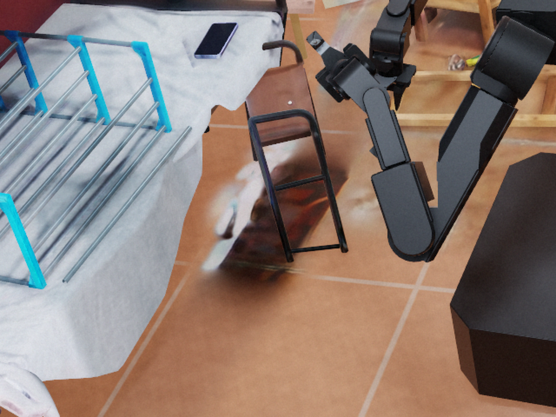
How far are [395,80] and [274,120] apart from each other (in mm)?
489

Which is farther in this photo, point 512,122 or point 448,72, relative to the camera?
point 448,72

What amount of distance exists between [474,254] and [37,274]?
0.96 meters

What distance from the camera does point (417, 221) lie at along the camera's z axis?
228.0 cm

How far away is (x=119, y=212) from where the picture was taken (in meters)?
2.83

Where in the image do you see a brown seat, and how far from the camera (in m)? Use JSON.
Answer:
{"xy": [272, 94], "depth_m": 3.283}

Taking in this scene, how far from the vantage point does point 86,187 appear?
279.4 centimetres

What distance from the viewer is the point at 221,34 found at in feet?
10.96

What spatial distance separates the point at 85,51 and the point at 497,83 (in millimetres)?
1164

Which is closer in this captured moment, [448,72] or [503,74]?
[503,74]

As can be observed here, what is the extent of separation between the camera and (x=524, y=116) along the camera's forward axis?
352.1 cm

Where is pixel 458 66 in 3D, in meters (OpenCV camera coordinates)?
(0.545, -0.430, 3.803)

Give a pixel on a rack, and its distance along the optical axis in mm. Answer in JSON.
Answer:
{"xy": [168, 153], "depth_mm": 2969}

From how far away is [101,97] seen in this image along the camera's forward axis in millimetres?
3102

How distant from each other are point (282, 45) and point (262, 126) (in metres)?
0.29

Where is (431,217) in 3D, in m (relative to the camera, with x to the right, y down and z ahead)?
(0.278, 0.017, 2.281)

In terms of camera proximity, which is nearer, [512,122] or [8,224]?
[8,224]

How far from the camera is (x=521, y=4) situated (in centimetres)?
230.0

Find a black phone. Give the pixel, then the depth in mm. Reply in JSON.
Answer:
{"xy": [210, 48], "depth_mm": 3297}

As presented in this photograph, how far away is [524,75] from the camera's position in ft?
7.29
